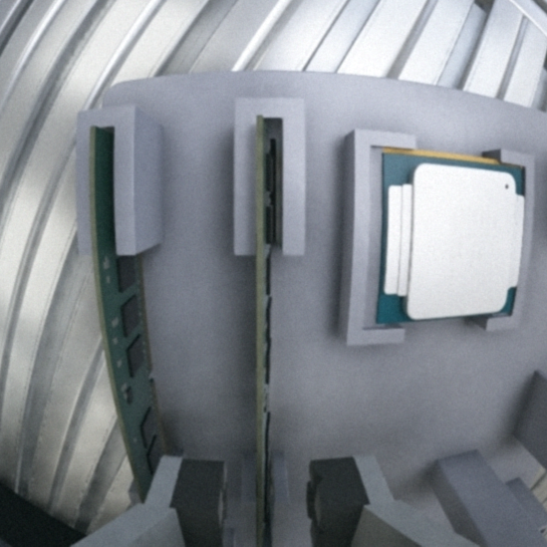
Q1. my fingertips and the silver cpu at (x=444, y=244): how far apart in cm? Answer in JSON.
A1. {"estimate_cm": 7.6}

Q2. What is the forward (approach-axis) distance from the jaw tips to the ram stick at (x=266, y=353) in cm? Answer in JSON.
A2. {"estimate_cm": 1.6}

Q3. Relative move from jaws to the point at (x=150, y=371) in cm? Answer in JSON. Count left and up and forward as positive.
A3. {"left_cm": 3.7, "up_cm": 1.1, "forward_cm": 3.3}

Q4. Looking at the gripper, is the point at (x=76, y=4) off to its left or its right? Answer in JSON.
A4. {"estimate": "left"}

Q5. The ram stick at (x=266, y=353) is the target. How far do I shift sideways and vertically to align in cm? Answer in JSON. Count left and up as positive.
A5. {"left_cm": 0.0, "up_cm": 2.7}

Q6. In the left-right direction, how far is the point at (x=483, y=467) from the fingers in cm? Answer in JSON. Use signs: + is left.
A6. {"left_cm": -9.2}

